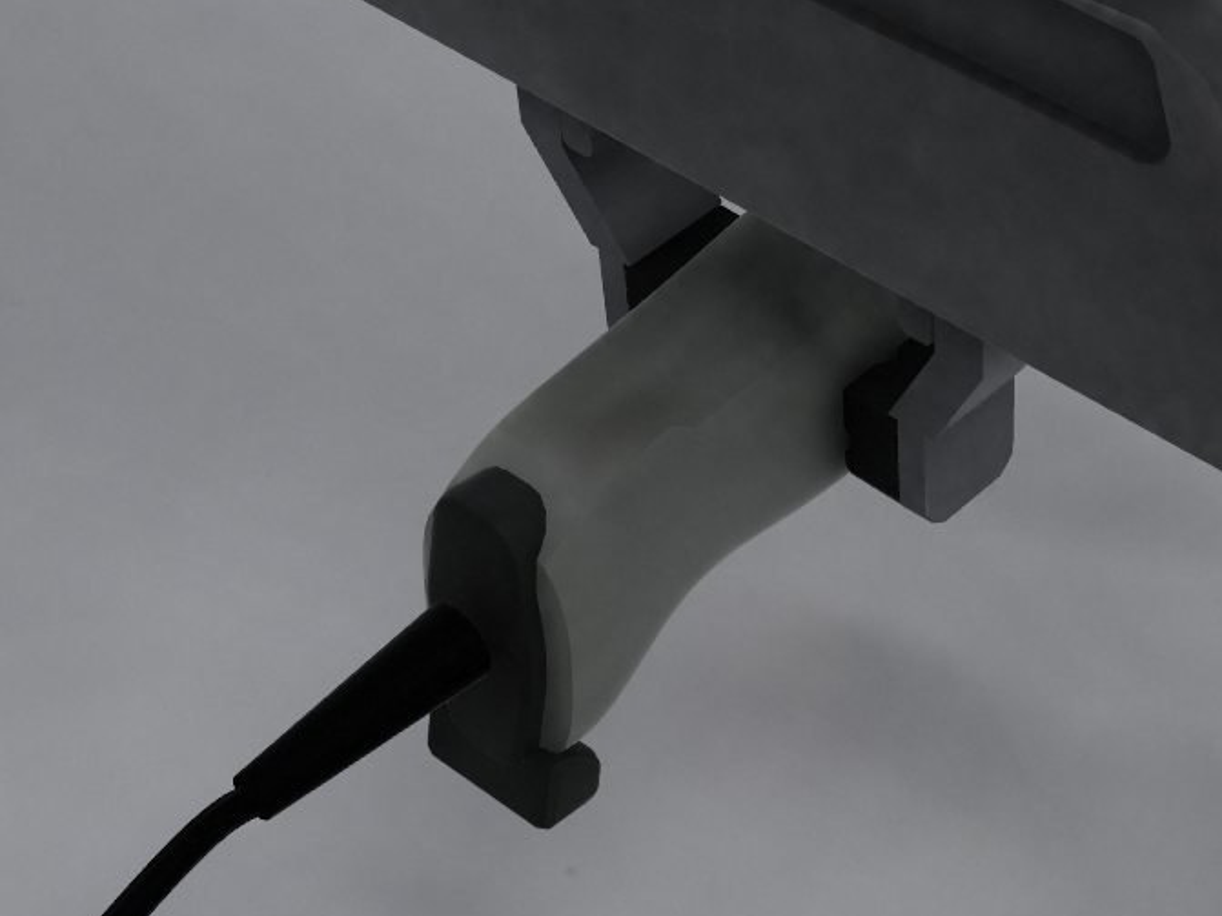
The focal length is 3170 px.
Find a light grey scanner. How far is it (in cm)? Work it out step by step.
Location: (534, 636)
Endpoints: (462, 464), (665, 624)
Size in pixels = √((665 − 462)² + (624 − 464)²) = 258 px
True size ≈ 3.3 cm
Depth = focal length × true size / size in pixels = 3170 × 3.3 / 258 = 40.5 cm
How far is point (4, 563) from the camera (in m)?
0.535
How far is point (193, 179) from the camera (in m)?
0.623
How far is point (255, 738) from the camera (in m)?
0.505
